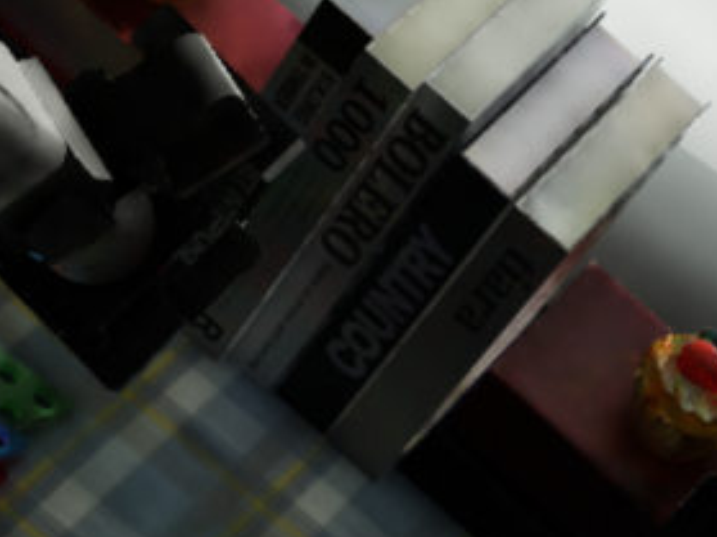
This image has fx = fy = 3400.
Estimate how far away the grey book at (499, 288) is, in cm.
176.8
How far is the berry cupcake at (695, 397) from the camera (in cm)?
178.7
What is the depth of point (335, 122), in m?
1.643
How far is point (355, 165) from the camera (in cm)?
165.2
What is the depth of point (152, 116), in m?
1.484
